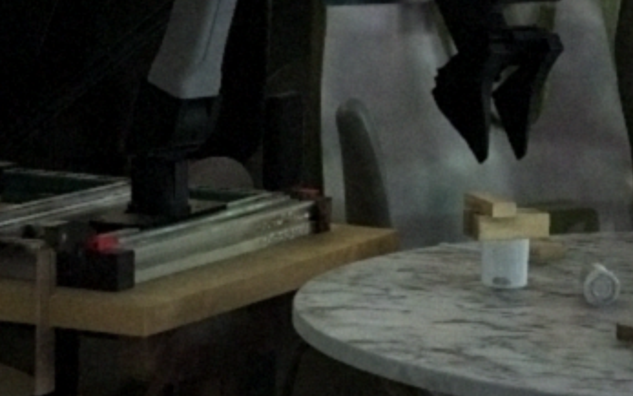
**Question:** At what distance from the camera does the wooden block at (548, 250) appear (metres)? Roughly is fine.
**Answer:** 3.6 meters

**Question:** Which is nearer to the camera, would you say: the spot at (212, 139) or the spot at (225, 13)?
**Answer:** The spot at (225, 13)

**Question:** Let me check the distance from the wooden block at (548, 250) to the spot at (212, 139). [metres] Roughly is fine.
**Answer:** 1.4 meters

**Question:** Pick the farther one: the spot at (360, 364) or the spot at (274, 354).
**Answer:** The spot at (274, 354)

**Question:** depth check: the spot at (559, 179) beyond the spot at (272, 205)?
**Answer:** Yes

**Question:** Work out how far the spot at (212, 174) is from the camera's viewpoint. [metres] Roughly is fine.
**Answer:** 4.8 meters

